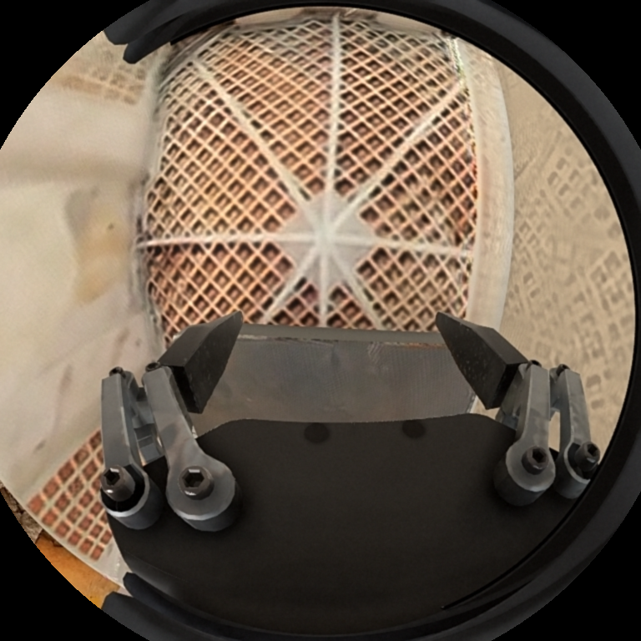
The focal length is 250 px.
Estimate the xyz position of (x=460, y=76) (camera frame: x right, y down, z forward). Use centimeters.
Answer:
(11.3, -19.8, 10.9)

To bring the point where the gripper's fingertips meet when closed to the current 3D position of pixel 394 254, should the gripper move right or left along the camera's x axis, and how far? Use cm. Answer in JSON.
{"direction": "right", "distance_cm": 3.9}

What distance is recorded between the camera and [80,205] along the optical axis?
0.301 feet

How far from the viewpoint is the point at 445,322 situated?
0.11 meters

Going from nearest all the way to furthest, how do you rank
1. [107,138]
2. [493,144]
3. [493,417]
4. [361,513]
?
[361,513]
[107,138]
[493,144]
[493,417]

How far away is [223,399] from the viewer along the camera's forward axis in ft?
0.55

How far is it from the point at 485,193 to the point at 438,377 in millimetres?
141

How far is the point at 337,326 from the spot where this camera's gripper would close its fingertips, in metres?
0.04

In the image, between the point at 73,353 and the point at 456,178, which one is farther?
the point at 456,178

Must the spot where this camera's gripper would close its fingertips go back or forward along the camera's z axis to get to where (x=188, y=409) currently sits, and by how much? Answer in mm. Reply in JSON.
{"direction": "back", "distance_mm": 60}

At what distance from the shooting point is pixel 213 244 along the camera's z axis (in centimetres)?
15.8

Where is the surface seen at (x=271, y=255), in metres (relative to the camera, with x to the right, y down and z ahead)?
(-0.032, -0.043, 0.160)

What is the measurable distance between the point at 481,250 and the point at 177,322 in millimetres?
239

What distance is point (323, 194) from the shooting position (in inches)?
5.82

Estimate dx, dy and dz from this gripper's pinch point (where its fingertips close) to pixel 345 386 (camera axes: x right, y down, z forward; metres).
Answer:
(0.006, 0.050, 0.026)

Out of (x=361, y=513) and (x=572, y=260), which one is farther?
(x=572, y=260)

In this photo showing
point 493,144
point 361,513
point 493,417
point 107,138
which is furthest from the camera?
point 493,417

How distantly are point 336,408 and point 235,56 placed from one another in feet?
0.94

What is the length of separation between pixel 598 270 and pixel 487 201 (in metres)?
0.10

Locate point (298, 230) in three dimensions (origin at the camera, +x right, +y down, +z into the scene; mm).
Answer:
(-14, -58, 155)

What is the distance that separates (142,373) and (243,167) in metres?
0.18

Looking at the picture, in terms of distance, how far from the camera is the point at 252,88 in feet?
0.40

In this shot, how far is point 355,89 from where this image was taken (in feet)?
0.40

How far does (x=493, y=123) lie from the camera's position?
0.396 feet

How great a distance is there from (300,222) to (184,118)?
0.434 ft

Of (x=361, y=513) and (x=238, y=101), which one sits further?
(x=238, y=101)

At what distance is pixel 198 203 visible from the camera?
149 mm
